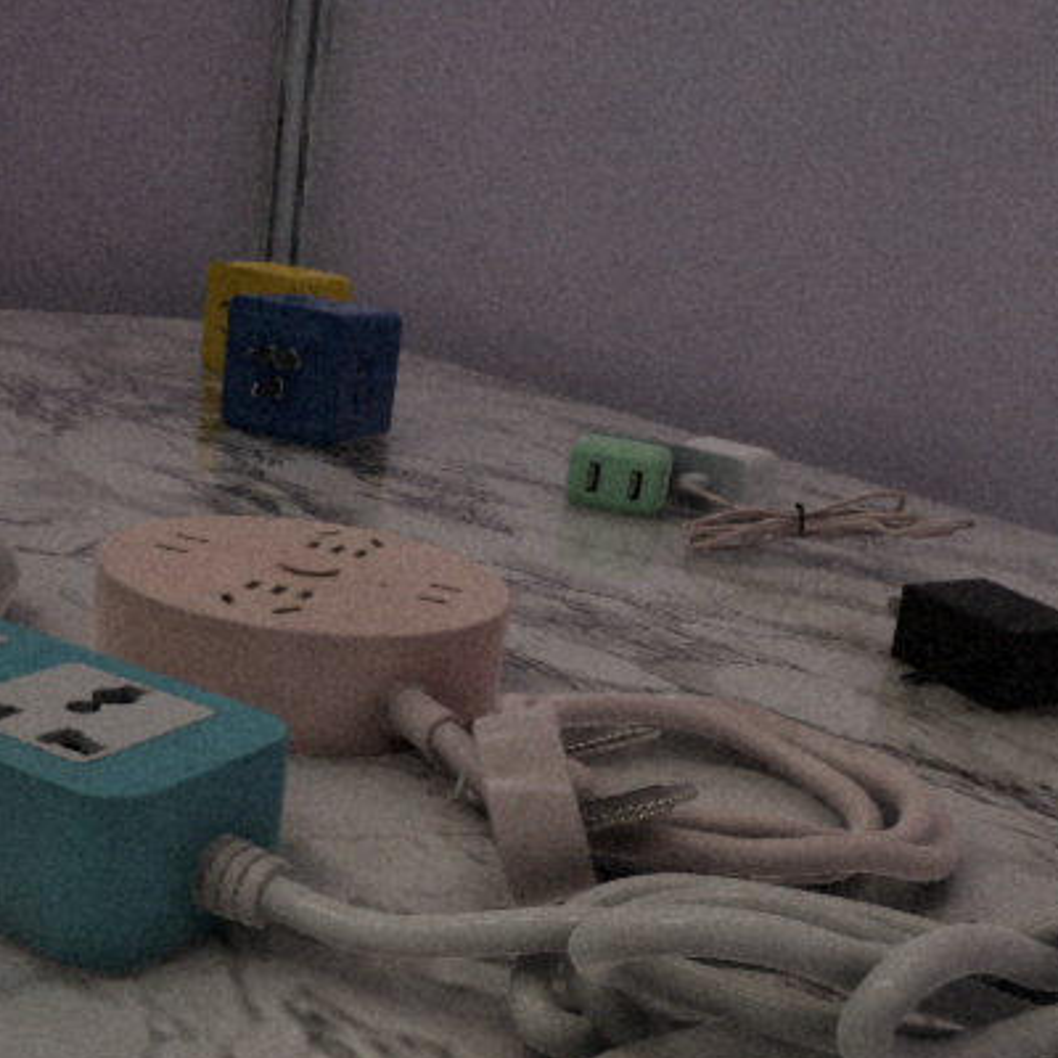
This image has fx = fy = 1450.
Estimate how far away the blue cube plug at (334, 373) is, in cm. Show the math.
Physical size ≈ 8.1 cm
Edge pixels: (224, 361), (396, 381)
Size in pixels = √((396 − 224)² + (381 − 361)²) = 173 px
Distance = focal length × physical size ÷ size in pixels = 1450 × 8.1 ÷ 173 = 67.9 cm
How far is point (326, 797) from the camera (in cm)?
30.3
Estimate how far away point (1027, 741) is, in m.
0.41
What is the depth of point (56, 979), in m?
0.23
